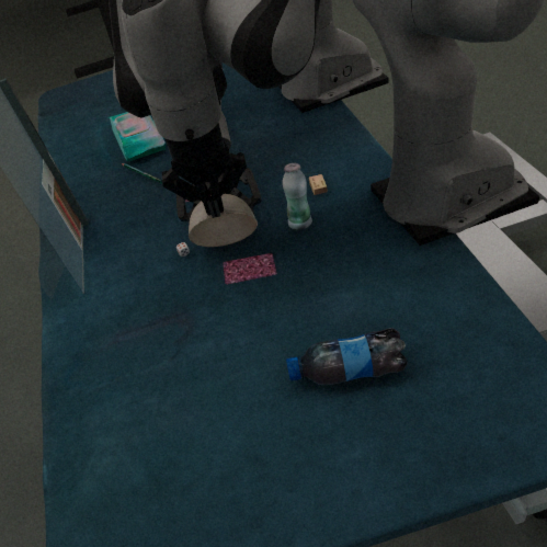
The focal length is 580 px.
[INFO] breadth of the drink bottle at (375, 362): 2.0 inches
[INFO] the drink bottle at (375, 362) max extent: 5.2 inches
[INFO] the pink patterned card at (232, 268) depth estimate: 38.0 inches
[INFO] dist the drink bottle at (375, 362) to the cream bowl at (237, 228): 15.2 inches
[INFO] which farther the white bottle at (299, 198) or the drink bottle at (375, 362): the white bottle
[INFO] dist the clear file folder at (36, 227) to the white bottle at (299, 198): 17.7 inches
[INFO] the clear file folder at (36, 227) depth (from camera): 39.1 inches
